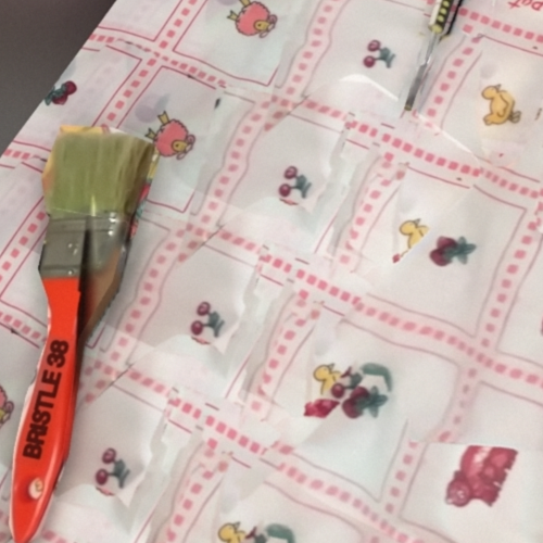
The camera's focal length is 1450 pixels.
Report the depth value at pixel 36,451. [m]
0.659 m.
Need depth of the orange paint brush at 86,215 from the camera. [m]
0.712 m.
Guess how far pixel 88,317 is from the lens. [m]
0.684 m.
